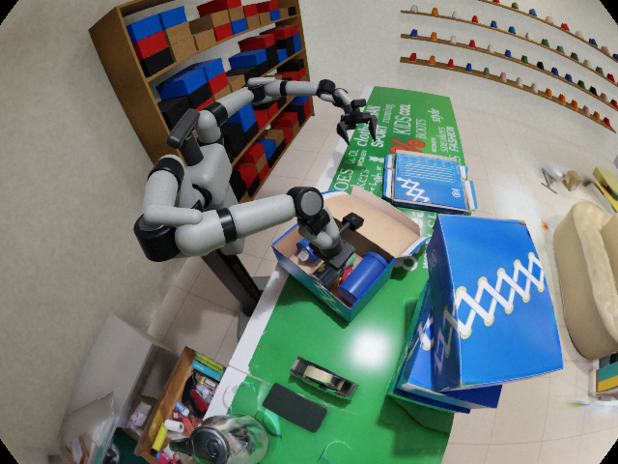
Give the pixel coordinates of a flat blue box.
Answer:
(436, 186)

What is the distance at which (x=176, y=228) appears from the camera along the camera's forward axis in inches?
15.64

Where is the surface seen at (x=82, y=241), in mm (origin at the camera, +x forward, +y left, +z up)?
(1150, 1404, -57)

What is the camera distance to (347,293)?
69.8 cm

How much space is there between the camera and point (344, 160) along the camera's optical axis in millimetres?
1164

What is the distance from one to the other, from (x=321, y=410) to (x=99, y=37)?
6.490ft

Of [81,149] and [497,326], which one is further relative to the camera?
[81,149]

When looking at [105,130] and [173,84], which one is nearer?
[105,130]

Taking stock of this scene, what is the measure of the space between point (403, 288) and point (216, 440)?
2.144ft

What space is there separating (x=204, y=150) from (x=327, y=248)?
51.2cm

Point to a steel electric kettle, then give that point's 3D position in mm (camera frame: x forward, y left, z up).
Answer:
(238, 431), at (418, 150, -427)

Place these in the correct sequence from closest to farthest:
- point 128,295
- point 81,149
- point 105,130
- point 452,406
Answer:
point 452,406, point 81,149, point 105,130, point 128,295

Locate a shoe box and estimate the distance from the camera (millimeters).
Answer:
[476,332], 306 millimeters

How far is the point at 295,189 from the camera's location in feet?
1.608

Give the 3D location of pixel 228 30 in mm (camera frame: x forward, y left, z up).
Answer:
(1465, 616, 1538)

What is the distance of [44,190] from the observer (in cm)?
84.9

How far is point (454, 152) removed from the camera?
1.134m

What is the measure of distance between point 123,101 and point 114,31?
485 mm

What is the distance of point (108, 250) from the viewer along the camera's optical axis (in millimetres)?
1358

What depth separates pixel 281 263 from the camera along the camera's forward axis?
0.829 metres
